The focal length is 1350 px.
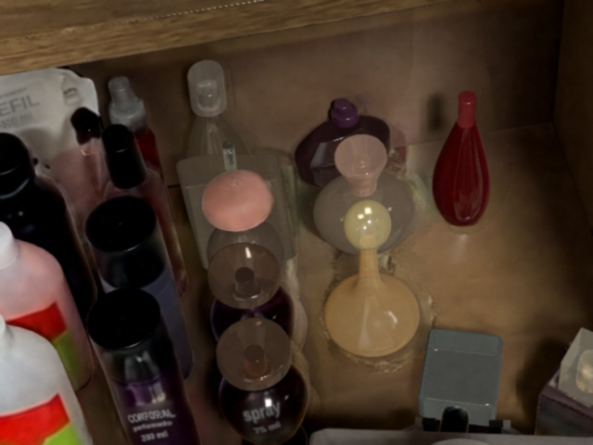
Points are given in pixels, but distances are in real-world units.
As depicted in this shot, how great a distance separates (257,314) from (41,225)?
0.574ft

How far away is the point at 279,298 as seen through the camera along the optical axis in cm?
97.8

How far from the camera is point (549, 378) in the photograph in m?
0.954

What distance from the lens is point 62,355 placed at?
100.2 cm

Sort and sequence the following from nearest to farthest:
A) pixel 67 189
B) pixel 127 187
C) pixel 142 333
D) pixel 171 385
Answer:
1. pixel 142 333
2. pixel 171 385
3. pixel 127 187
4. pixel 67 189

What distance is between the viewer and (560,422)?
3.144ft

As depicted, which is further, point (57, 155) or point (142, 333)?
point (57, 155)

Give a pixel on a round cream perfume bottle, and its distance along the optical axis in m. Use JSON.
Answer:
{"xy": [389, 316], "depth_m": 1.034}

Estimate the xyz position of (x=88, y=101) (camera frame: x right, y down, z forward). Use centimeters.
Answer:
(-15.6, -9.1, 101.1)

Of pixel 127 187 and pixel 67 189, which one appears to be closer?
pixel 127 187

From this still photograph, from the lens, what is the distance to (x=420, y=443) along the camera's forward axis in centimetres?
87.4

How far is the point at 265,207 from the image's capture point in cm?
96.6

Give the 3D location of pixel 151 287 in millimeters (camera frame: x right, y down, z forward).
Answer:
(-101, 46, 942)

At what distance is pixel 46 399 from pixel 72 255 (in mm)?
167

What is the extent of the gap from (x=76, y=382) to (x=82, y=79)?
234 millimetres

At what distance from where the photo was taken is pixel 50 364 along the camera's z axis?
895mm

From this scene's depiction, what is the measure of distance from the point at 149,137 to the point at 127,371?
0.249 m

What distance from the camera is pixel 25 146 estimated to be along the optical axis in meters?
0.966
